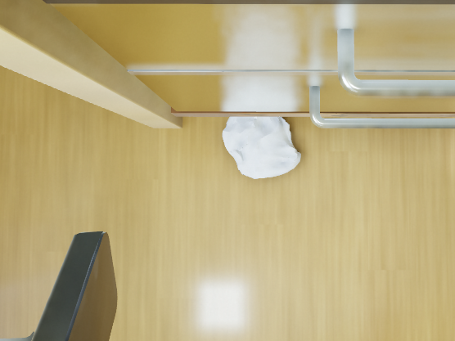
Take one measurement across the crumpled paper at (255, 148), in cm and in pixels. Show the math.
Actual size: about 10.2 cm
Endpoints: (226, 148), (295, 148)
Apparent size = 295 - 226 = 69 px
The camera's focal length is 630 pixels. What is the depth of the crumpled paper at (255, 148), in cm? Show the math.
Distance from the camera = focal length * actual size / apparent size = 630 * 10.2 / 69 = 93.1 cm
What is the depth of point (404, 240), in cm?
95.8
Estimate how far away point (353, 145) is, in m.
0.967
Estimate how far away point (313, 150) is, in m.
0.966
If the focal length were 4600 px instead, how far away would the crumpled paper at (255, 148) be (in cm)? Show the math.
Distance from the camera = focal length * actual size / apparent size = 4600 * 10.2 / 69 = 680.0 cm
